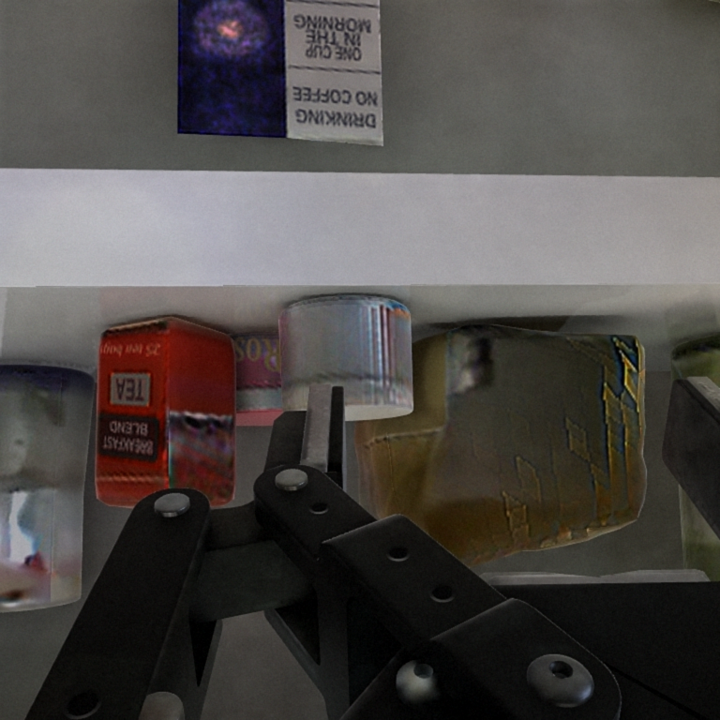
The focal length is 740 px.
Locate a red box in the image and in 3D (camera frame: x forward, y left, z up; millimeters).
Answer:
(194,387), at (272, 61, -10)

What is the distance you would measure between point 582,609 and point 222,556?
0.054m

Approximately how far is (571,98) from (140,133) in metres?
0.280

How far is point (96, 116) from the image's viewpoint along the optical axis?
17.79 inches

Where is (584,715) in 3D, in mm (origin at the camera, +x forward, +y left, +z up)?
(69, -21, -33)

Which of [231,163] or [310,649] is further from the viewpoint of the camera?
[231,163]

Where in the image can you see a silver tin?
(307,337)

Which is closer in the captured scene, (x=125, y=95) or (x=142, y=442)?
(x=142, y=442)

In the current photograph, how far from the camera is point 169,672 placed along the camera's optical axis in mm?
91

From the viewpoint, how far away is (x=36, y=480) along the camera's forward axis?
0.349 metres

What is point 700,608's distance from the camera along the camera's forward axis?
94 mm

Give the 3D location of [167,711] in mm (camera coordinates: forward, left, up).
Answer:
(80, 21, -38)

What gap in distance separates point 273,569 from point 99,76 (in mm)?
424

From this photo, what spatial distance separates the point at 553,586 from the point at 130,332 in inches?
8.35

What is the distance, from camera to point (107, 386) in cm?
27.5

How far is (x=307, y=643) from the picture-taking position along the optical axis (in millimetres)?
114

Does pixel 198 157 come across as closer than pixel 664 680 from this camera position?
No

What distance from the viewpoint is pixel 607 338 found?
29.0 centimetres

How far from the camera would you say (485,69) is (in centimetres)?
48.7
